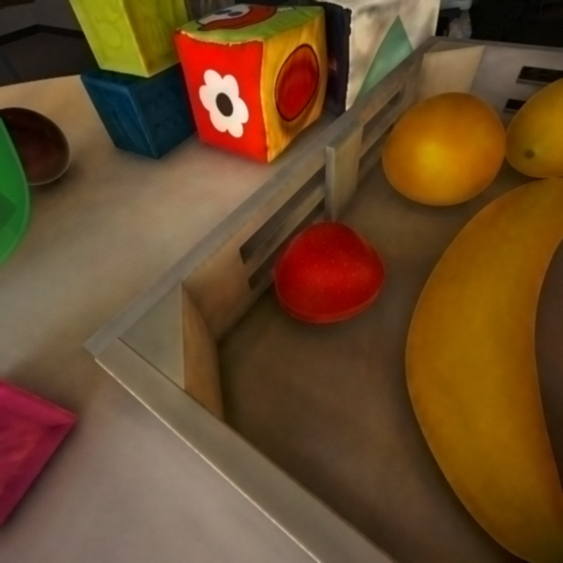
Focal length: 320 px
The small red fruit near [310, 280] has a depth from the camera of 4.7 inches.
Comparing how far the yellow orange fruit near [438, 166] and the yellow banana near [486, 318] are from the camera, the farther is the yellow orange fruit.
A grasp on the small red fruit near [310, 280] requires a jaw opening of about 1.7 inches.
